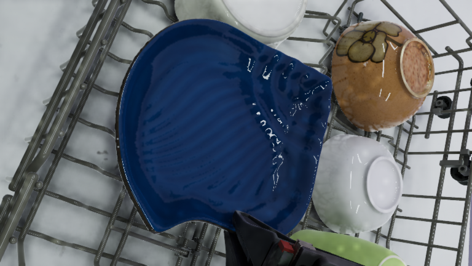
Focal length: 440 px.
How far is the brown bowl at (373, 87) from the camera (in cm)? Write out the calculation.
Real span ~ 12.1 cm
Edges: (372, 20), (393, 126)
Span in the image = sqrt((393 - 372)**2 + (126 - 20)**2) = 108 px
Distance from the camera = focal length * real span / span in the image = 440 * 12.1 / 108 = 49.3 cm
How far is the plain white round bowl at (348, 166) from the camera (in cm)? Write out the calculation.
Real span ~ 10.4 cm
Edges: (348, 233), (368, 138)
Span in the image = sqrt((368 - 348)**2 + (233 - 138)**2) = 97 px
Distance from the camera = focal length * real span / span in the image = 440 * 10.4 / 97 = 47.2 cm
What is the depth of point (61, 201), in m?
0.33
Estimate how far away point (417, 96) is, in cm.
47.1
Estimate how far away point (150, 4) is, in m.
0.37
